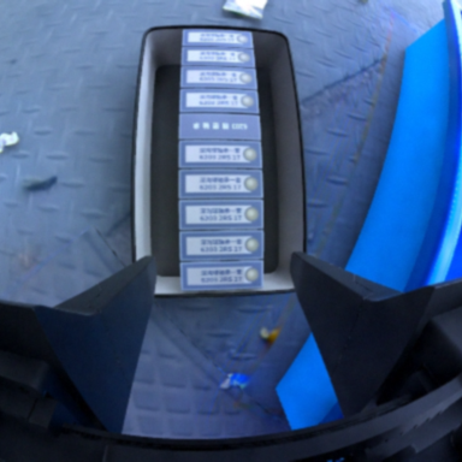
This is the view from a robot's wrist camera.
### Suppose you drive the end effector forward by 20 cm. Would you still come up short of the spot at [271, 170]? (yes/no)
no

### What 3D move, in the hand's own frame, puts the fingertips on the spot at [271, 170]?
4.1 cm right, then 3.1 cm up, then 8.3 cm forward

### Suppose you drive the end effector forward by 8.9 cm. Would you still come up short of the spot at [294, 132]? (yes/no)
no

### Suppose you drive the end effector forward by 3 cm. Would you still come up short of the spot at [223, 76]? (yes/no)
yes

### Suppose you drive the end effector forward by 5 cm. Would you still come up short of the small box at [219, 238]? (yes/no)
no

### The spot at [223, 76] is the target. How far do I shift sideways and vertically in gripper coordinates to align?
0.3 cm right, then 9.2 cm up

